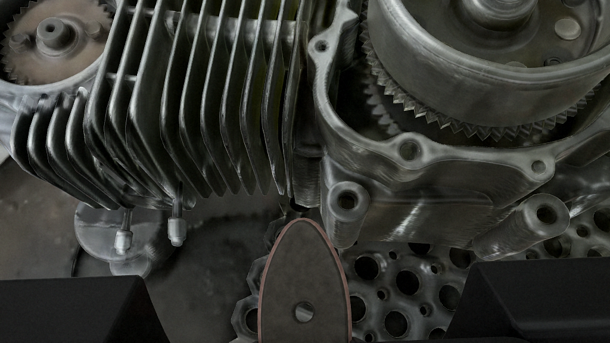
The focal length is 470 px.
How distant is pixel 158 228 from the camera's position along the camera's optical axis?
38.6 cm

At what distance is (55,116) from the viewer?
0.788 ft

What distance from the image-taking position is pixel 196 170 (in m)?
0.29

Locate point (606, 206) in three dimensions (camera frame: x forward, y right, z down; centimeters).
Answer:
(42.5, 27.4, 3.2)

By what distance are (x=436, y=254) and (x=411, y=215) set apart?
169 millimetres

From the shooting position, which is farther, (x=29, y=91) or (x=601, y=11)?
(x=29, y=91)

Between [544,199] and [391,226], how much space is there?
0.306ft

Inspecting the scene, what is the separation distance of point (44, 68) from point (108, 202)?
0.09m

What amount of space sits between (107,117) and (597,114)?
8.79 inches

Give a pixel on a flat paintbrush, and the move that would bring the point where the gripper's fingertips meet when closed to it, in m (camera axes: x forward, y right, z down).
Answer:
(286, 272), offset (-0.003, -0.005, -0.027)

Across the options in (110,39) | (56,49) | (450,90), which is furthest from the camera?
(56,49)

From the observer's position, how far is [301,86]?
0.823ft

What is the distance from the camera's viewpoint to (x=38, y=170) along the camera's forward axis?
0.25 m

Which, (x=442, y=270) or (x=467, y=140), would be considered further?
(x=442, y=270)

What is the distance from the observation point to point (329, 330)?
14.6 cm

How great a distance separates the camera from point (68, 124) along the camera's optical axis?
0.773ft

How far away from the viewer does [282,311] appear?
149mm

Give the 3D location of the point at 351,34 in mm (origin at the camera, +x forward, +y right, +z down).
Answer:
(231, 23, -68)
